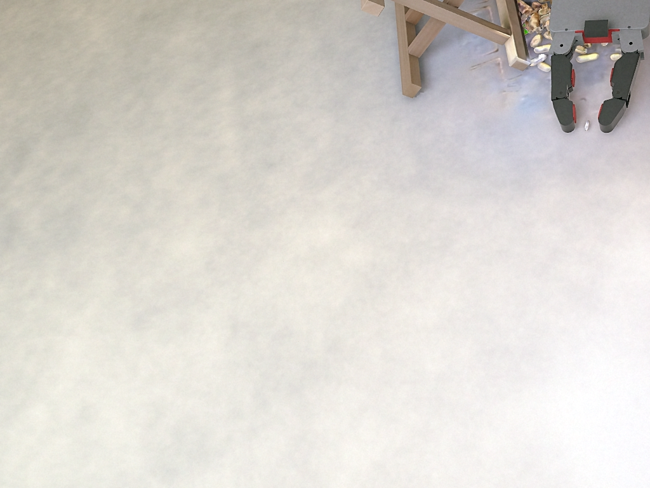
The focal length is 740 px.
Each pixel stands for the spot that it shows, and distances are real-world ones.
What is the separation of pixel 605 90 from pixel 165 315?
0.96 m

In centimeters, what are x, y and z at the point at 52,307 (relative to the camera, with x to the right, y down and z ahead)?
(-59.0, 13.8, 160.9)

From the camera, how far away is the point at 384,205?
145.1cm

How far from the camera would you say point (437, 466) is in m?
1.15

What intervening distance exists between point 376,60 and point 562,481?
0.99 meters

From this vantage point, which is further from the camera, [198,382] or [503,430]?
[198,382]

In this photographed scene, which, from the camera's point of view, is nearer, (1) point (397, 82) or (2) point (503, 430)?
(2) point (503, 430)

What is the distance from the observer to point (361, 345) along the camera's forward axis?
4.290ft

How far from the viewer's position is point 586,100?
1419 millimetres

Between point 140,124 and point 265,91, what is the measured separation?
335 millimetres

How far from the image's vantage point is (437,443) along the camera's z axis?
3.846 ft

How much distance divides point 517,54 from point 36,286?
3.757 feet

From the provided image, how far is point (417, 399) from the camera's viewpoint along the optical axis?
1.22 m

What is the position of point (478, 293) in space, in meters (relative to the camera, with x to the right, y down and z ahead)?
(0.266, 0.086, 1.284)

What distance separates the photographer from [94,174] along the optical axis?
1793 mm

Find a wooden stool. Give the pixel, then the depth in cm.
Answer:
(406,45), 160.2 cm

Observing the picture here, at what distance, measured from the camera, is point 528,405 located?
45.51 inches

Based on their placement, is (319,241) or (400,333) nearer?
(400,333)
